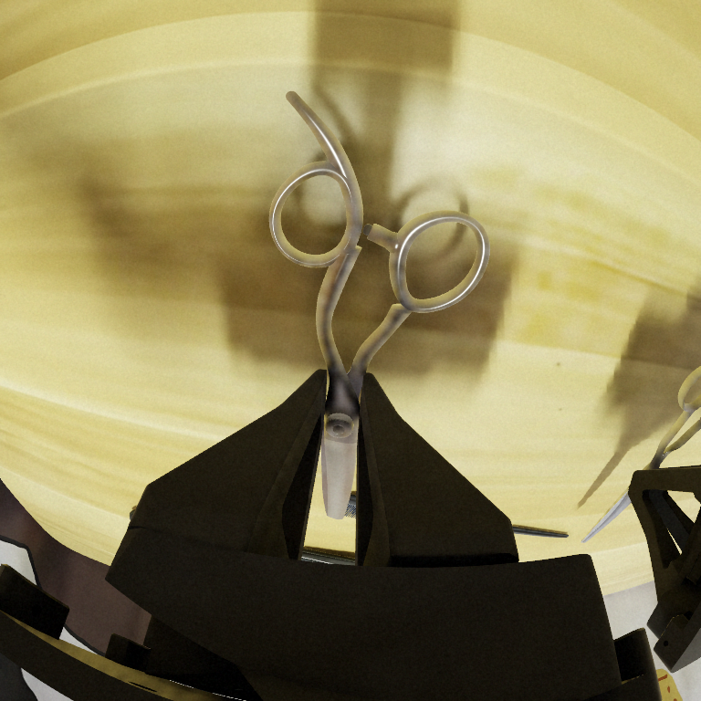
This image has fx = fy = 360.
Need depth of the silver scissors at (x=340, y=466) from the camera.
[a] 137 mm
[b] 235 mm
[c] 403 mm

a

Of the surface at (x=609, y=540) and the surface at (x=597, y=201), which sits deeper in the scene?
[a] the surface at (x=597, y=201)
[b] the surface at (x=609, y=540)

b

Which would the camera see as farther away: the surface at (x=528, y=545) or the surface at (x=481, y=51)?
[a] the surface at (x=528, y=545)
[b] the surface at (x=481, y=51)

a

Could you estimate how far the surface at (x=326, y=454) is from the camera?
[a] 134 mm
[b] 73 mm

a

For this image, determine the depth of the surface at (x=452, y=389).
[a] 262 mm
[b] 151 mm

b

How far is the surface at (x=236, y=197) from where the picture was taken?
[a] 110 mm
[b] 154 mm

a

